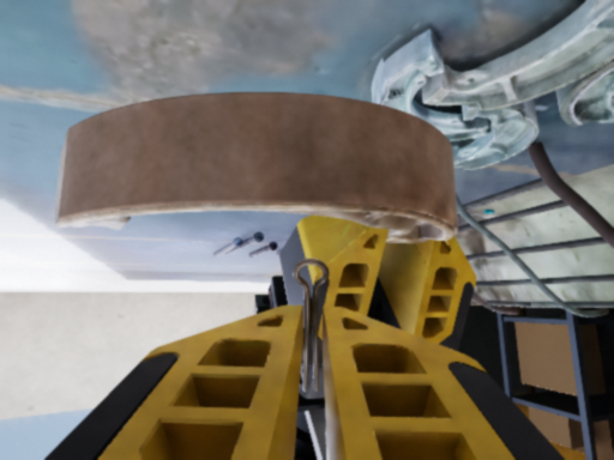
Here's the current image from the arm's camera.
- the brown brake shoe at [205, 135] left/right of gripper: left
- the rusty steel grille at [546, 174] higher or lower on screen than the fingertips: higher
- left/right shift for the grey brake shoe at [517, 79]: 0.12 m to the right
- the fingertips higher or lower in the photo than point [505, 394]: higher
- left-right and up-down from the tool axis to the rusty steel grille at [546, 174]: 0.21 m to the right and 0.07 m down
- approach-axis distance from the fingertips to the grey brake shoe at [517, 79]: 0.18 m
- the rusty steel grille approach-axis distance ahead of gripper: 0.26 m
